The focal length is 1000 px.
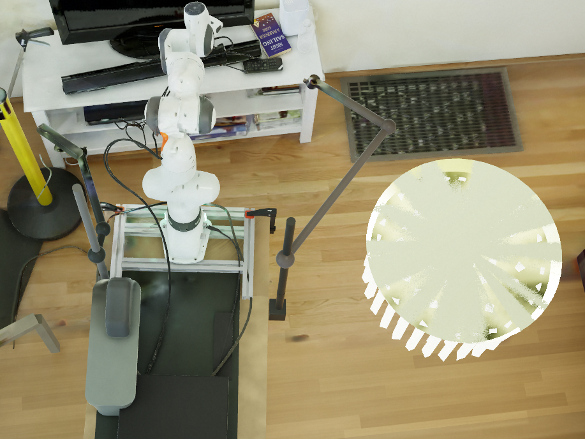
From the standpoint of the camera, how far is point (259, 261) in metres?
3.66

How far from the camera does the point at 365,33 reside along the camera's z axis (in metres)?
4.52

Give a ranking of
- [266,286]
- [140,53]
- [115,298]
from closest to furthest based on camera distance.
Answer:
1. [115,298]
2. [266,286]
3. [140,53]

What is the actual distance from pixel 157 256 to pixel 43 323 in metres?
0.60

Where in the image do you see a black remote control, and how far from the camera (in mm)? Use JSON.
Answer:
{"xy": [260, 67], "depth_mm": 4079}

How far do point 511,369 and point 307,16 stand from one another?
1741mm

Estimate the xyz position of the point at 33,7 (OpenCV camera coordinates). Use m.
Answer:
(-1.046, -0.854, 4.042)

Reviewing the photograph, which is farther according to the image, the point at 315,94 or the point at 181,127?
the point at 315,94

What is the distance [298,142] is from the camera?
184.53 inches

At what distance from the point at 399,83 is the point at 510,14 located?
622 mm

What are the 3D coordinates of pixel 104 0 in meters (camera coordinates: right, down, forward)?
(-0.720, -0.835, 3.827)

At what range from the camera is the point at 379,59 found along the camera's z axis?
15.593ft

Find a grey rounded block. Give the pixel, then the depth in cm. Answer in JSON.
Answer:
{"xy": [115, 306], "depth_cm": 332.0}

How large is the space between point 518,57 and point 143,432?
2707mm

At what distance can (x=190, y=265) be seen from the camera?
361.1cm

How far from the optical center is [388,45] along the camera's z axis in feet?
15.23

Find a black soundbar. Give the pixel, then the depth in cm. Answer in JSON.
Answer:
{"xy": [131, 75], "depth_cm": 399.8}

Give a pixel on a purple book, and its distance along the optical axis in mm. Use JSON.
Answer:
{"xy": [273, 43], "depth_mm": 4125}

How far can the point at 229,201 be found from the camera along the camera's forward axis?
14.944 ft

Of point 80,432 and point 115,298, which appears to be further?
point 80,432

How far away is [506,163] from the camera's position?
15.431 feet
